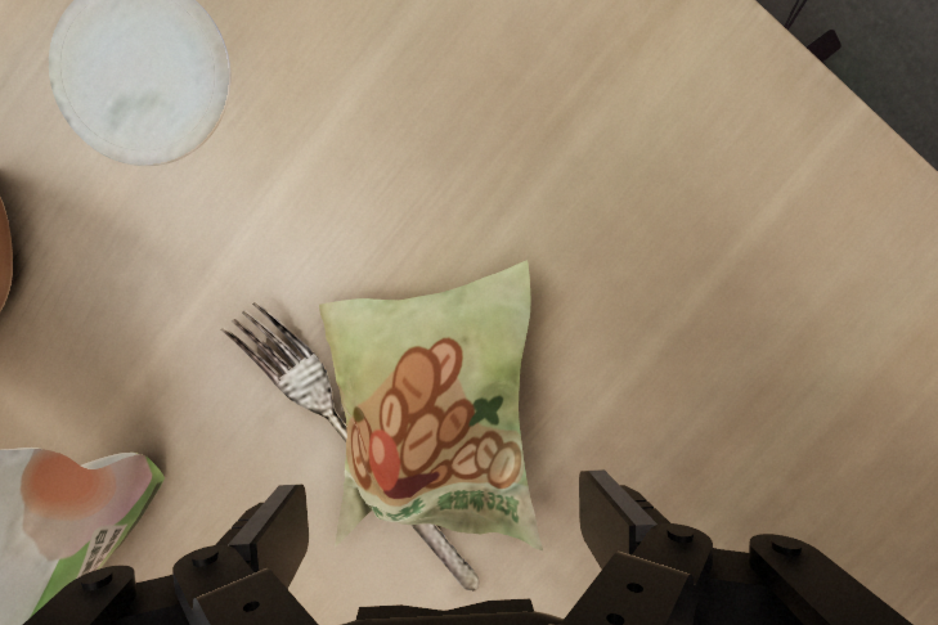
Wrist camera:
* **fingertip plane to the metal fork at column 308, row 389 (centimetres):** 6.8
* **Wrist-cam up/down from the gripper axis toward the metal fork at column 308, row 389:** up
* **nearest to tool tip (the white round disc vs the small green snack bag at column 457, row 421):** small green snack bag
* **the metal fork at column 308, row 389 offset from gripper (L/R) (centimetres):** 6.2 left
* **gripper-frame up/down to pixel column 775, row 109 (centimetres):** 14.9 up
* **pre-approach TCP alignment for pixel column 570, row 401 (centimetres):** 6.1 right, then 1.6 up
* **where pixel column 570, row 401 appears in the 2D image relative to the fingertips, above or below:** above
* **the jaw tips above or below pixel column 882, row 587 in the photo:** above
